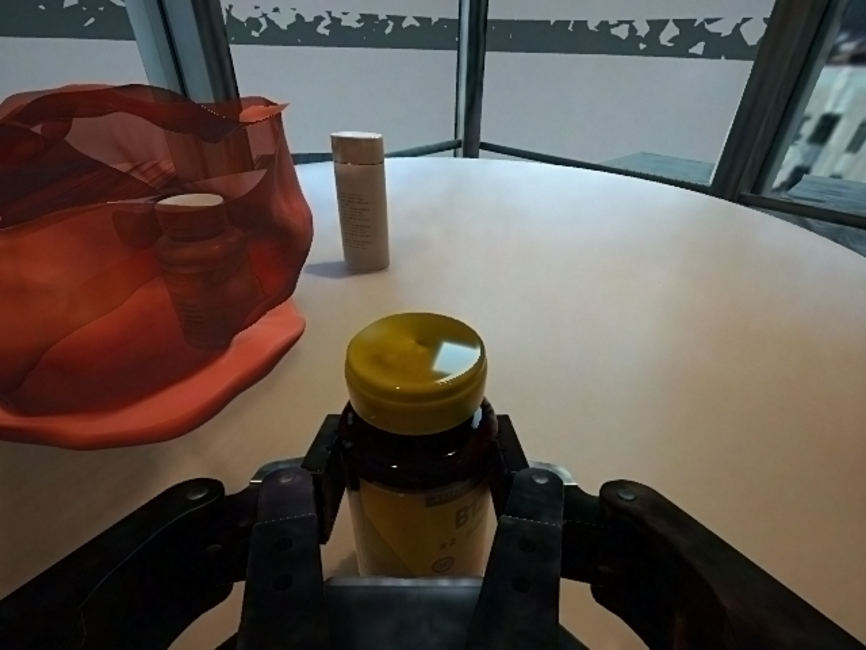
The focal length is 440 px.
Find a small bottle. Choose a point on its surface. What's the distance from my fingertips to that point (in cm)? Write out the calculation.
Where the fingertips would meet: pixel (419, 440), depth ≈ 15.4 cm
Small bottle: pixel (366, 228), depth ≈ 39.5 cm
Forward = object depth − fingertip depth = 39.5 − 15.4 = 24.1 cm
Right of the fingertips ≈ -5.5 cm
Down from the fingertips ≈ -12.6 cm
Distance = √(forward² + right² + down²) = √(24.1² + (-5.5)² + (-12.6)²) = 27.7 cm
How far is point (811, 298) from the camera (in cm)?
37.8
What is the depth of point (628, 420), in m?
0.253
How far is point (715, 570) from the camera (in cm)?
7.7
